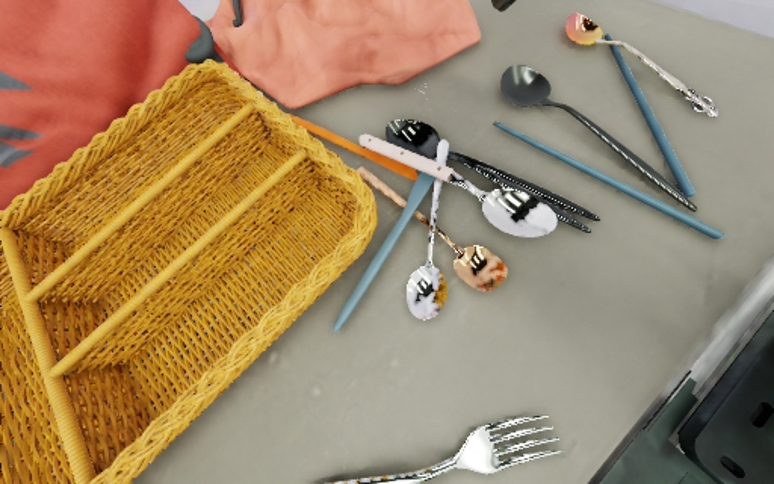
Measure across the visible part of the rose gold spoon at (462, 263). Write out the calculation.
Actual size ≈ 2.9 cm
Edges: (456, 273), (475, 245)
Size in the image = √((475 - 456)² + (273 - 245)²) = 34 px
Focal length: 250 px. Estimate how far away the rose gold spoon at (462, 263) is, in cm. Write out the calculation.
Depth = focal length · actual size / size in the image = 250 · 2.9 / 34 = 21.3 cm
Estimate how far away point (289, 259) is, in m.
0.24
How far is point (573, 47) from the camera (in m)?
0.27
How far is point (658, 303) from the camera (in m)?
0.18
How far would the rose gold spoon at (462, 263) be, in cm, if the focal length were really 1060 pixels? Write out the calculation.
Depth = focal length · actual size / size in the image = 1060 · 2.9 / 34 = 90.4 cm
